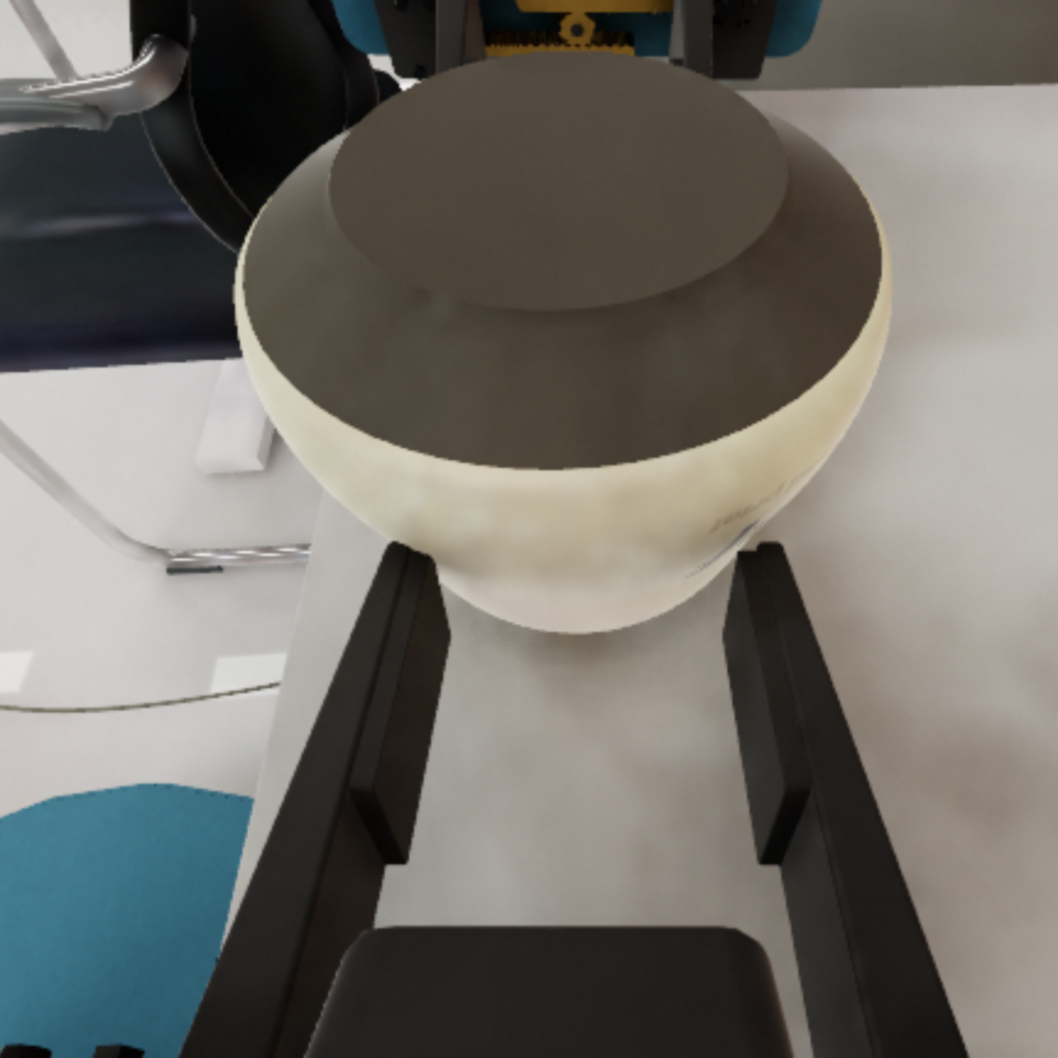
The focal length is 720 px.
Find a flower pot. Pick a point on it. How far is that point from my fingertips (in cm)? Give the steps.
Where the fingertips would meet: pixel (585, 594), depth ≈ 12.2 cm
Flower pot: pixel (510, 385), depth ≈ 9.3 cm
Forward = object depth − fingertip depth = 9.3 − 12.2 = -2.9 cm
Right of the fingertips ≈ -0.9 cm
Down from the fingertips ≈ -3.0 cm
Distance = √(forward² + right² + down²) = √((-2.9)² + (-0.9)² + (-3.0)²) = 4.3 cm
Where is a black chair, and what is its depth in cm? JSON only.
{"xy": [37, 233], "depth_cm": 73.7}
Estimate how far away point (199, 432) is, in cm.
117.3
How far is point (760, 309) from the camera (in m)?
0.10
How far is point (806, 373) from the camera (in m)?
0.10
